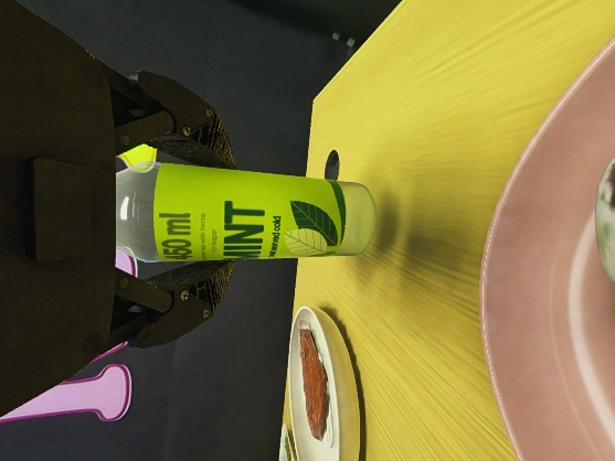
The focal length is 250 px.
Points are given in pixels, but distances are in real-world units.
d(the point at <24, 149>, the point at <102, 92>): 24 millimetres
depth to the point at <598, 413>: 80 millimetres
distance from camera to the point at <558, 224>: 90 millimetres
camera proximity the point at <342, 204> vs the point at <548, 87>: The point at <548, 87>
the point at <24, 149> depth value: 53 millimetres
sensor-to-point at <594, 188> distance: 82 millimetres
